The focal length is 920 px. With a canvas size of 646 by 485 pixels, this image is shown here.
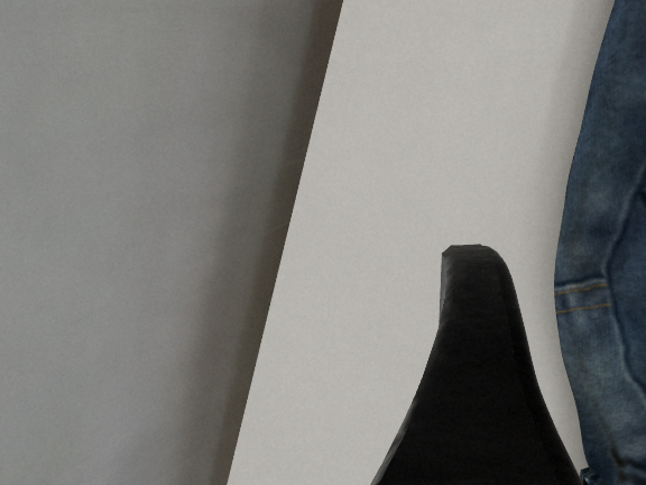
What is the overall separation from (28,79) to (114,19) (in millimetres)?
34

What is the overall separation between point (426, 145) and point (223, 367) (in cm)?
17.5

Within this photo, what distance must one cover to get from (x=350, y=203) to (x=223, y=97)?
0.233ft

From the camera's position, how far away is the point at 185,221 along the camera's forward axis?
34.2 cm

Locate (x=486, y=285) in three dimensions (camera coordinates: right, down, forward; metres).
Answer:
(0.017, 0.004, 0.094)

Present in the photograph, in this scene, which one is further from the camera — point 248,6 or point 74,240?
point 248,6

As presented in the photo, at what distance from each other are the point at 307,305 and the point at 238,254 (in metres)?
0.07

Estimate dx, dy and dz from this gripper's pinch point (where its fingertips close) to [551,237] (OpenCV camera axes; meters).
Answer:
(0.019, -0.008, 0.146)

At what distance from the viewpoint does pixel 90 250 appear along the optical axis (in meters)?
0.30

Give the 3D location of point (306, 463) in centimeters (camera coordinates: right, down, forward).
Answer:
(-0.6, 8.0, 33.5)

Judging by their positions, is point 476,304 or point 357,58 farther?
point 357,58

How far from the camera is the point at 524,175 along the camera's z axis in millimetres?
260

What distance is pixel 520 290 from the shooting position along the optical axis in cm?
27.0

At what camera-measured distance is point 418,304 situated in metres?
0.29

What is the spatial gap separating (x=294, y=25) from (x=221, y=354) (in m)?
0.14

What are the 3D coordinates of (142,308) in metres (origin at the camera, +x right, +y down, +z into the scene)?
(-0.066, 0.024, 0.340)

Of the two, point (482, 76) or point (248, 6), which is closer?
point (482, 76)

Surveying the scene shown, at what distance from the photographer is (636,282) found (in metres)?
0.23

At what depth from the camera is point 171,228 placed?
0.34 metres

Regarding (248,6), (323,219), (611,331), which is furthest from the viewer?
(248,6)

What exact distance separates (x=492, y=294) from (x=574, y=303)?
0.15m

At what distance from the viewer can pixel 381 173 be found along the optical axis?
286 millimetres

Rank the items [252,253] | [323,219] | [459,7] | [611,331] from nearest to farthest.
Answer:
[611,331]
[459,7]
[323,219]
[252,253]

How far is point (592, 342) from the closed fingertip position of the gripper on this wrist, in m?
0.13

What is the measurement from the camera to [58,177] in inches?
10.93

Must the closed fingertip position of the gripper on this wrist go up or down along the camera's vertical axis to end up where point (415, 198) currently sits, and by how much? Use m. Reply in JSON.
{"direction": "up", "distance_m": 0.021}

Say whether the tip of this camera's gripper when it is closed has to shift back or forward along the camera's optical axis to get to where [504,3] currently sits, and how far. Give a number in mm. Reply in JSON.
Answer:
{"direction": "forward", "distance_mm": 136}
